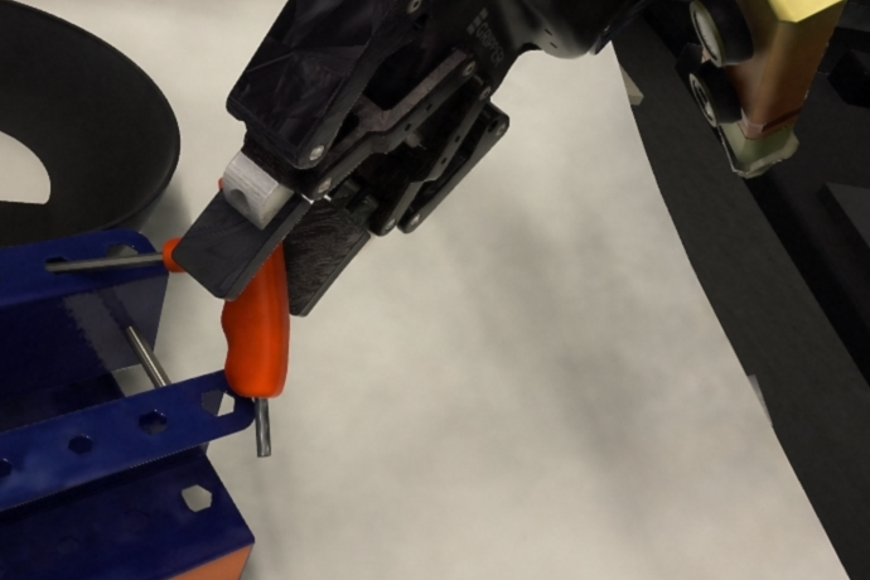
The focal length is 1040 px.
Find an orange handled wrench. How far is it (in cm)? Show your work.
Position in the image: (266, 347)
Endpoints: (226, 352), (288, 348)
Size in the image = √((288 - 226)² + (352 - 348)²) = 62 px
Physical size ≈ 1.9 cm
Distance = focal length × physical size / size in the image = 1040 × 1.9 / 62 = 31.9 cm
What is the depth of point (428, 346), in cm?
49.9
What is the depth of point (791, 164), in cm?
76.6
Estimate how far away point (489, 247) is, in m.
0.564
